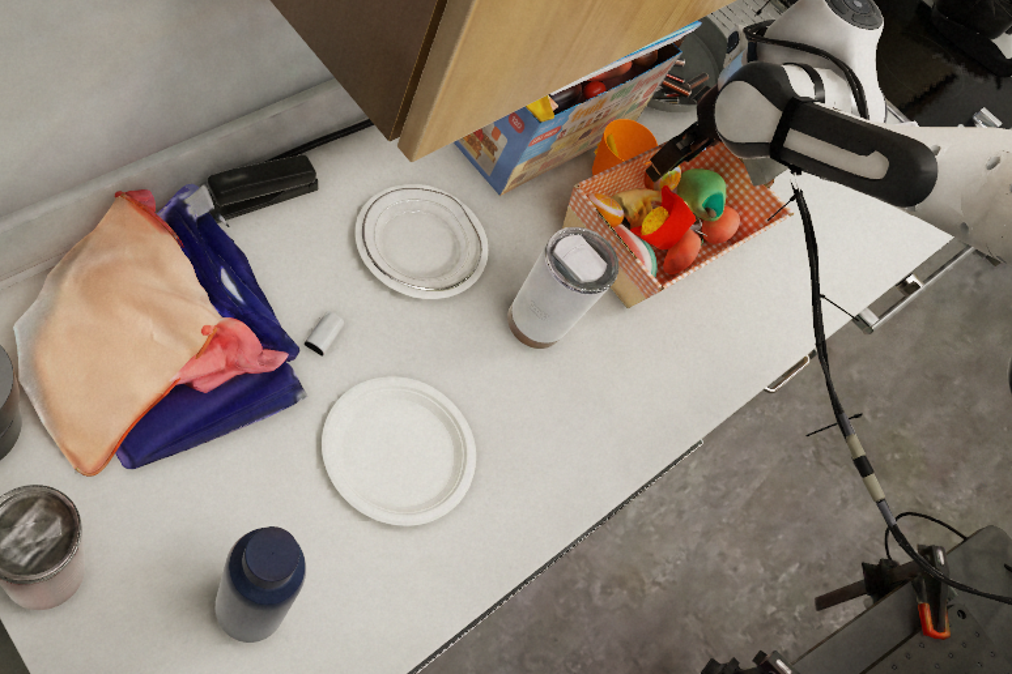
Ignore everything else; how wide is the plate @ (395, 235)? About 16.1 centimeters.
What is the width of the peach cloth @ (131, 304)? About 24.6 centimeters.
Please work out how wide the white plate @ (429, 461) is. About 17.9 centimeters.
